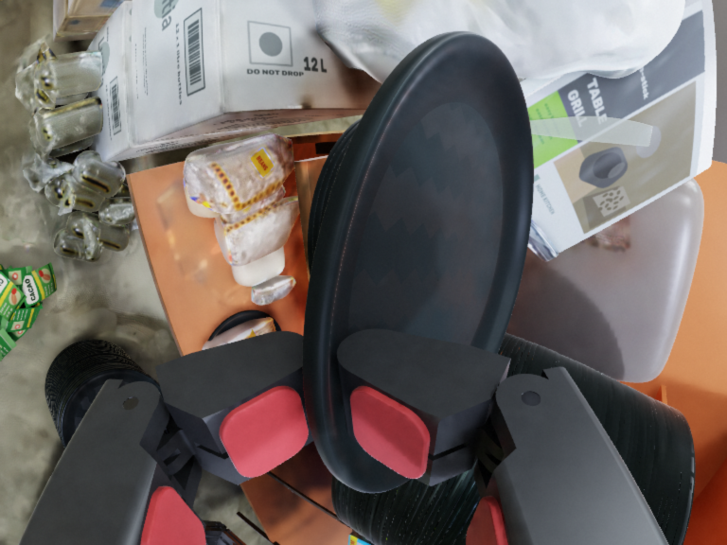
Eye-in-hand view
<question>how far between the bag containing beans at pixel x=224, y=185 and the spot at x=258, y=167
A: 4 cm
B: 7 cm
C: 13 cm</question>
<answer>B</answer>
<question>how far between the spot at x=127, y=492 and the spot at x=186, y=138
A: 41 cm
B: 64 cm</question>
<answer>B</answer>
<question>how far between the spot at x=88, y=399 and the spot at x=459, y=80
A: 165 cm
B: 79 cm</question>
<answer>B</answer>
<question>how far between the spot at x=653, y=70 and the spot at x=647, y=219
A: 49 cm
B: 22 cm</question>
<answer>B</answer>
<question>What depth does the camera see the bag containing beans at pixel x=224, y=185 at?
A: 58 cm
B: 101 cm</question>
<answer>A</answer>
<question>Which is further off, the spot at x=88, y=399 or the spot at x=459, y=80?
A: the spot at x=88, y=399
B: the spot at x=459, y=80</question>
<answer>A</answer>
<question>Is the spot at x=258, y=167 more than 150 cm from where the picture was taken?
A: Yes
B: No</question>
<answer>B</answer>
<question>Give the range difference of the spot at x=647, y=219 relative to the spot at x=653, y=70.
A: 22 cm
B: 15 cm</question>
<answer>B</answer>
